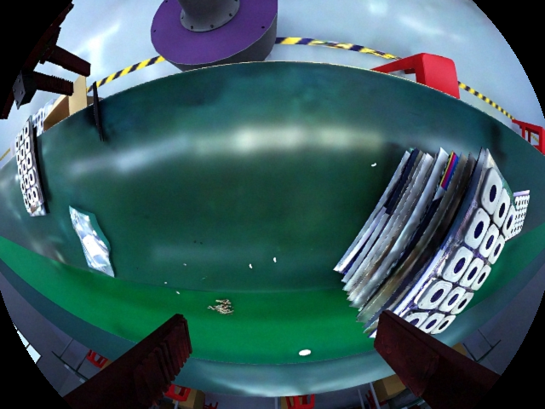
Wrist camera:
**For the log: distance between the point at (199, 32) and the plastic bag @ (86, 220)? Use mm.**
~759 mm

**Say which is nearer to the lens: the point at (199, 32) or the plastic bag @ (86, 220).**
The plastic bag @ (86, 220)

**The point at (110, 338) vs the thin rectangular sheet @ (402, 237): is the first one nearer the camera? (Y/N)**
N

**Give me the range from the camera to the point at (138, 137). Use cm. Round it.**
~23 cm

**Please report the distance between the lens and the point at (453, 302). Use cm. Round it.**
~15 cm

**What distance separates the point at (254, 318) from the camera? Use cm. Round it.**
~34 cm

